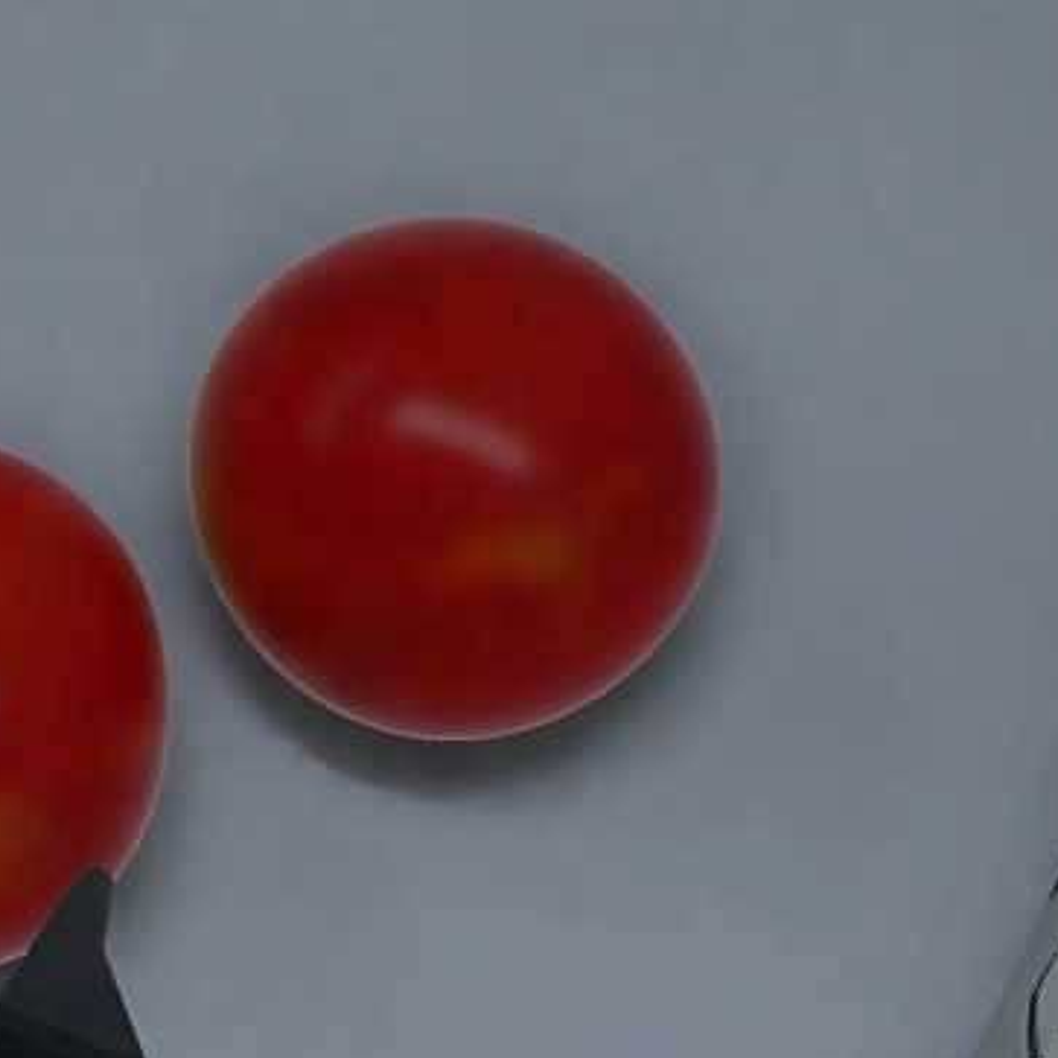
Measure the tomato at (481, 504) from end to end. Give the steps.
Physical size ≈ 7.3 cm
Endpoints: (265, 288), (640, 664)
Size in pixels = √((640 - 265)² + (664 - 288)²) = 531 px
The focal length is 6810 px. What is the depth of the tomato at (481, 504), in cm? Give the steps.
Distance = focal length × physical size / size in pixels = 6810 × 7.3 / 531 = 93.6 cm
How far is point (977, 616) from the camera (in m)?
0.97
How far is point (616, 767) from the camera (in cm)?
96.4
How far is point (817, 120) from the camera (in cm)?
97.8
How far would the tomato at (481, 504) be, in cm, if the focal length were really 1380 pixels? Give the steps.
Distance = focal length × physical size / size in pixels = 1380 × 7.3 / 531 = 19.0 cm
